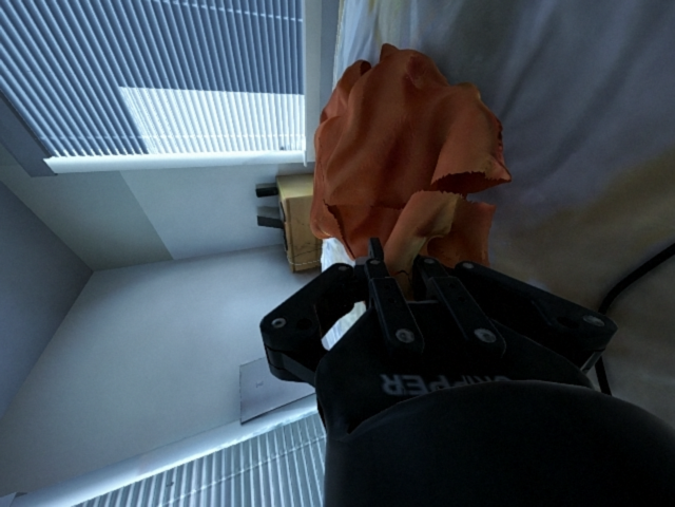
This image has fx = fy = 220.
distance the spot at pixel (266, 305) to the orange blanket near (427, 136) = 1923 mm.
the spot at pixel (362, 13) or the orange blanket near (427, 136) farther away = The spot at pixel (362, 13).
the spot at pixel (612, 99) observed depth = 153 mm.
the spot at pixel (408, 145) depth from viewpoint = 209 mm.
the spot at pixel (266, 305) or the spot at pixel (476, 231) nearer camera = The spot at pixel (476, 231).
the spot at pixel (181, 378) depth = 1440 mm.
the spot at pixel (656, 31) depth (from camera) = 131 mm.
